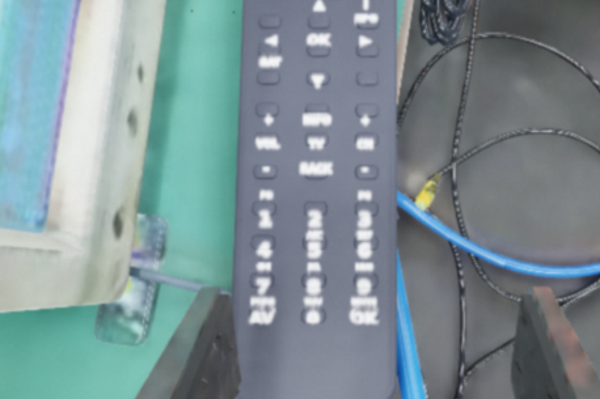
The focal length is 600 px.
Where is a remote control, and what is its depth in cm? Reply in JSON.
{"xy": [292, 339], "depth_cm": 17.1}
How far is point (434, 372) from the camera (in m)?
0.368
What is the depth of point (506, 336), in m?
0.372
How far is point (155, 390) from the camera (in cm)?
9.7
